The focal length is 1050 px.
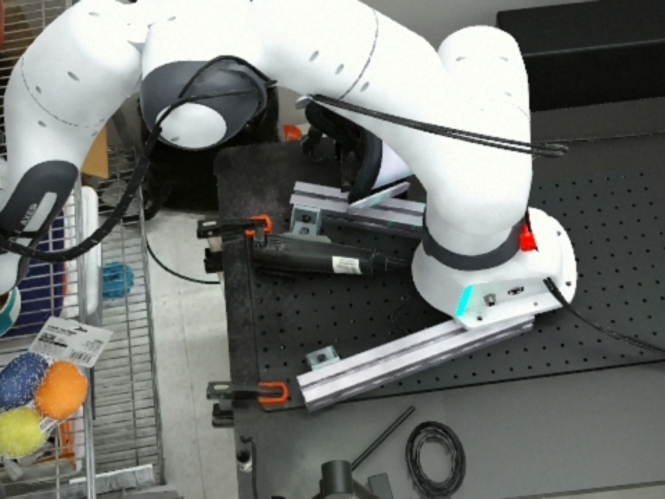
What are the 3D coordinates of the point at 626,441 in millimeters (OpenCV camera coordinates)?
(387, 252, 1397)

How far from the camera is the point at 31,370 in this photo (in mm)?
1461

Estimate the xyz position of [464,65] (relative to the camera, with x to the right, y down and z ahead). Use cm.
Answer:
(14.5, -20.1, 115.9)

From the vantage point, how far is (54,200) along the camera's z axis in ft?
3.76

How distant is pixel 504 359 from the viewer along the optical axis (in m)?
1.45

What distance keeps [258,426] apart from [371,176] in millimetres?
374

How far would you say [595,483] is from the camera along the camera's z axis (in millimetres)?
1371

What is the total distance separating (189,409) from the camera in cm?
226.5

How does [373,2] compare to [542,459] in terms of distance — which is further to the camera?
[373,2]

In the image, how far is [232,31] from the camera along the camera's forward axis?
1.02 m

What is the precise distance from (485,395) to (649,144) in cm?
48.8

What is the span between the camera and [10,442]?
1.42m

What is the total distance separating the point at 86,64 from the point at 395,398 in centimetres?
65.2

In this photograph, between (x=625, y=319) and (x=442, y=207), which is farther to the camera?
(x=625, y=319)

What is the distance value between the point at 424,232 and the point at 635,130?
18.68 inches

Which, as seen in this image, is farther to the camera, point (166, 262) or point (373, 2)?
point (166, 262)

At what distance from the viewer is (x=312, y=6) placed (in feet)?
3.30

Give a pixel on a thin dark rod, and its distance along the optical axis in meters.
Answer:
[370, 448], 1.398 meters
